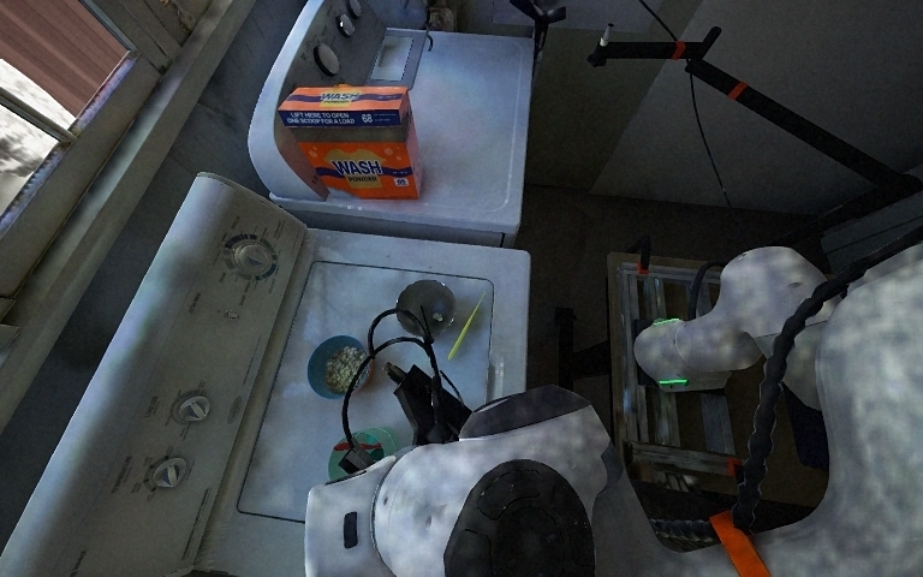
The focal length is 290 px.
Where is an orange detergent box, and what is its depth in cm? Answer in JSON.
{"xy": [340, 129], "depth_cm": 56.4}
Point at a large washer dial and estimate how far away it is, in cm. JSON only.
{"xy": [250, 251], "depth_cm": 57.4}
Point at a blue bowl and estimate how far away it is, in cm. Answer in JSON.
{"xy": [328, 345], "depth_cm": 59.0}
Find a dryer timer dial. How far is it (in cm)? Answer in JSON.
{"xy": [329, 58], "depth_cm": 77.1}
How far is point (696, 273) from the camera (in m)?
0.84
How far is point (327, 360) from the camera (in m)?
0.59
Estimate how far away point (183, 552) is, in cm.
48.1
